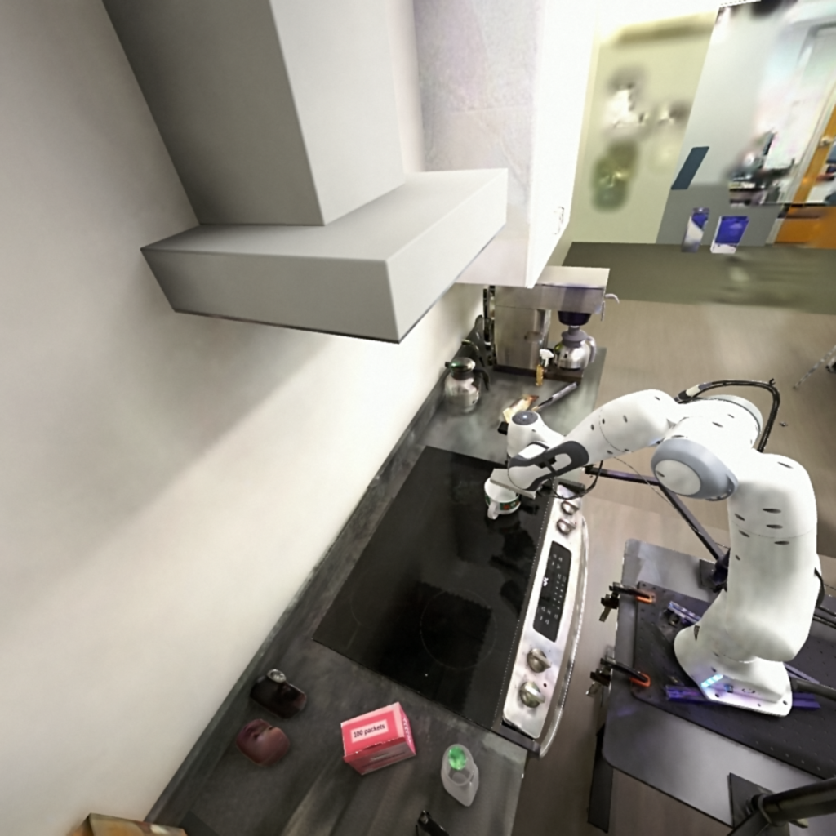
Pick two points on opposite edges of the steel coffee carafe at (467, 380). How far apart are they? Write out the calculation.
Physical size ≈ 21.8 cm
Opposite edges: (467, 357), (467, 406)
Size in the image = 406 - 357 = 49 px
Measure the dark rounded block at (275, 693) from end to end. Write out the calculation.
Physical size ≈ 12.5 cm
Opposite edges: (258, 678), (297, 714)
Size in the image = sqrt((297 - 258)^2 + (714 - 678)^2) = 53 px
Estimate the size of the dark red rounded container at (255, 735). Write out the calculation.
Physical size ≈ 10.6 cm
Opposite edges: (244, 727), (280, 757)
Size in the image = sqrt((280 - 244)^2 + (757 - 727)^2) = 47 px
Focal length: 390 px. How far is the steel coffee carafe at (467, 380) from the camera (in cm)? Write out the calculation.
Depth = focal length * physical size / size in the image = 390 * 21.8 / 49 = 173.5 cm
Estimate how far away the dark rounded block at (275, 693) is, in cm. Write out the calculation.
Depth = focal length * physical size / size in the image = 390 * 12.5 / 53 = 92.0 cm
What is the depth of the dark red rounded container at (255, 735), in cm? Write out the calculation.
Depth = focal length * physical size / size in the image = 390 * 10.6 / 47 = 88.0 cm
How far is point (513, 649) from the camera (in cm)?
100.4
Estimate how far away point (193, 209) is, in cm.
62.7
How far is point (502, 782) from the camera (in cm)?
82.2
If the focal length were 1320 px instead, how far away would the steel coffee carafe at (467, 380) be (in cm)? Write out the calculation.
Depth = focal length * physical size / size in the image = 1320 * 21.8 / 49 = 587.3 cm
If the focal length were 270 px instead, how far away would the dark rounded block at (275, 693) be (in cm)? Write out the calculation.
Depth = focal length * physical size / size in the image = 270 * 12.5 / 53 = 63.7 cm
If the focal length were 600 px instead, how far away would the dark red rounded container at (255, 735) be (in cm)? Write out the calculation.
Depth = focal length * physical size / size in the image = 600 * 10.6 / 47 = 135.3 cm
